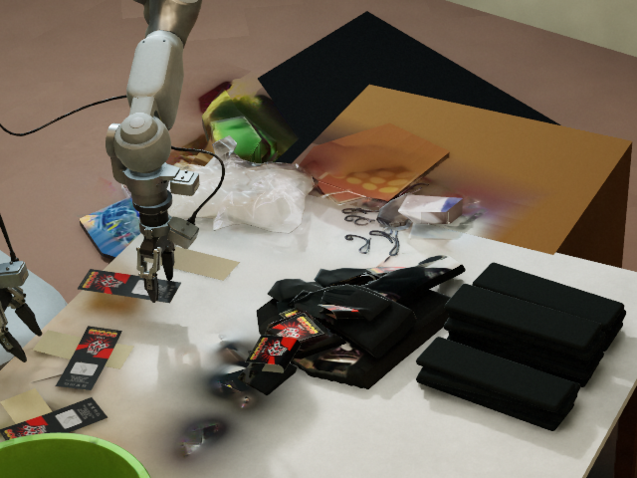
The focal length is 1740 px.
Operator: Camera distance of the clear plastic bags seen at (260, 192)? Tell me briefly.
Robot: 336 cm or so.
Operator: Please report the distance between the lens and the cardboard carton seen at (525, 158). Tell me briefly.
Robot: 354 cm from the camera.
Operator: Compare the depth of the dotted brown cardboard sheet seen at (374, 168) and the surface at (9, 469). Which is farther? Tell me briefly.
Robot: Probably the dotted brown cardboard sheet seen at (374, 168).
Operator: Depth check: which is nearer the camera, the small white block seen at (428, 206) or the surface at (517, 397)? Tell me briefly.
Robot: The surface at (517, 397).
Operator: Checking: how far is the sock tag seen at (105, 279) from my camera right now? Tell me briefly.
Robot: It's about 313 cm away.
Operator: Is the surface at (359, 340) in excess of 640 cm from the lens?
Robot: no
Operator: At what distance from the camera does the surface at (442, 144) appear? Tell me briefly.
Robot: It's about 360 cm away.
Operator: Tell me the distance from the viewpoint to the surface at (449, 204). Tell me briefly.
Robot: About 333 cm from the camera.
